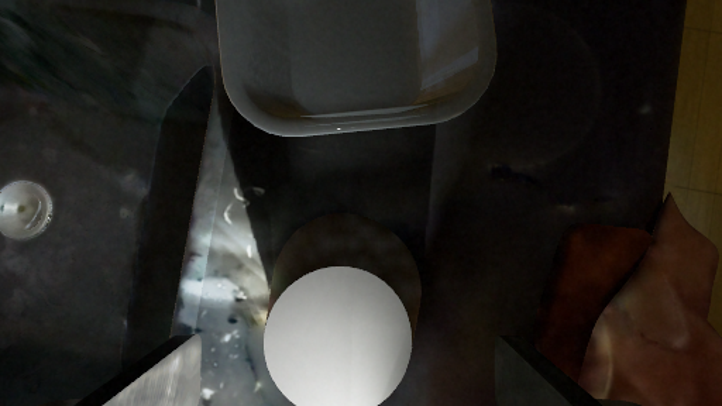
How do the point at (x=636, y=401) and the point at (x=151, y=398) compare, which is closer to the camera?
I'd say the point at (x=151, y=398).
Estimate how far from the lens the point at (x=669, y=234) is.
Close to 15.9 centimeters.
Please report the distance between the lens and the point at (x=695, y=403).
Approximately 12.1 centimeters.
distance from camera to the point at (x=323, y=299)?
Looks like 11.5 centimeters.
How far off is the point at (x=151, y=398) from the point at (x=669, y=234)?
Roughly 22.9 centimeters in a straight line.
